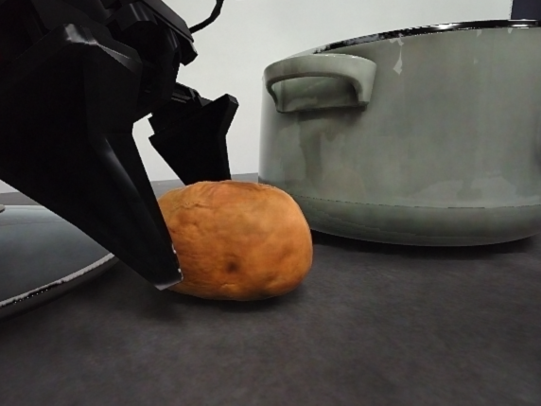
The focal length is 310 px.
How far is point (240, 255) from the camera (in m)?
0.128
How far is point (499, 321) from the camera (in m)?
0.131
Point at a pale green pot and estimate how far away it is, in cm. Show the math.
Location: (514, 134)
Edge pixels: (429, 25), (429, 246)
Span in the image = 246 - 25 = 221 px
Actual span ≈ 12.6 cm
Depth = focal length · actual span / span in the image = 310 · 12.6 / 221 = 17.7 cm
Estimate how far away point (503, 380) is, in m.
0.100
